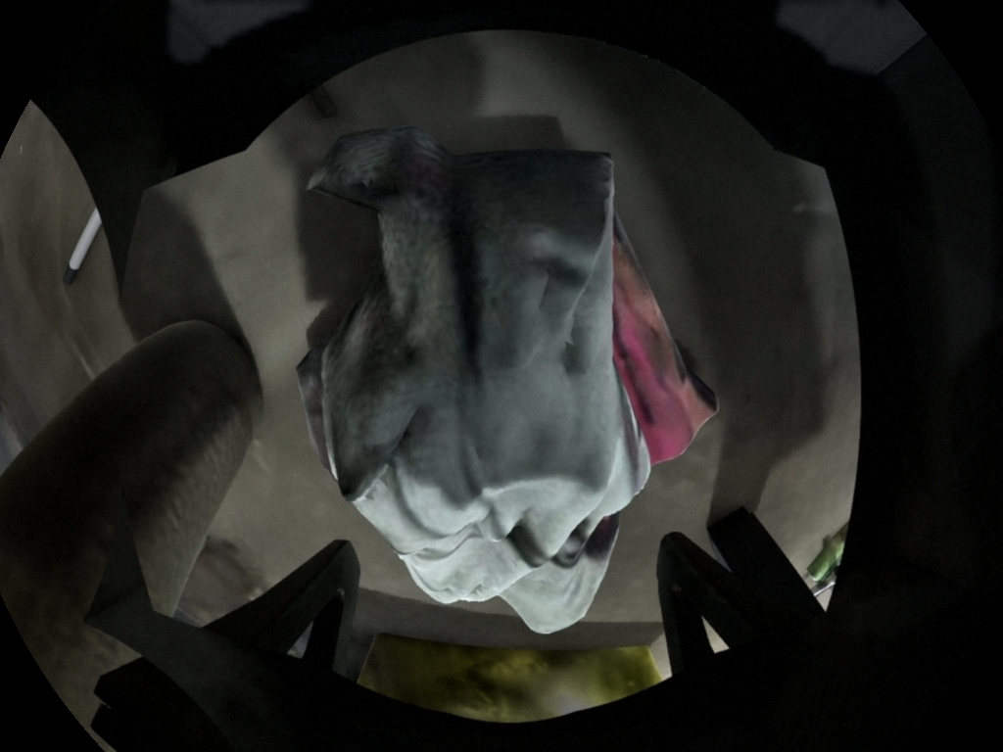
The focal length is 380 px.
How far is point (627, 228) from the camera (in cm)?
18.1
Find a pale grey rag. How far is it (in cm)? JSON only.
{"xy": [441, 354], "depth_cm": 9.9}
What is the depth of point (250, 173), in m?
0.16
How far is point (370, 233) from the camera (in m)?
0.18
